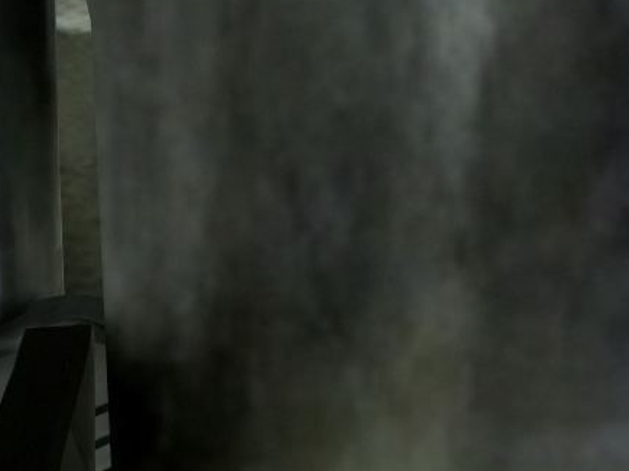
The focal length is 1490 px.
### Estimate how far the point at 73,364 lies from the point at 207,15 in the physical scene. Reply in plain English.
That's roughly 5.4 cm.

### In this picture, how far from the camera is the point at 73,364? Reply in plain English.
Around 14.3 cm.

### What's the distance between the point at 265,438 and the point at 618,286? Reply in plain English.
That's roughly 3.2 cm.

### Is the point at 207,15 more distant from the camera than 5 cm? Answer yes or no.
Yes.

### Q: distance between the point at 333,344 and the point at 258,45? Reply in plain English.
2.3 cm or so.

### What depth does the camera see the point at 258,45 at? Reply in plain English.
About 9.7 cm from the camera.

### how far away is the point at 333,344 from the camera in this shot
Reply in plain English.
Roughly 10.7 cm from the viewpoint.

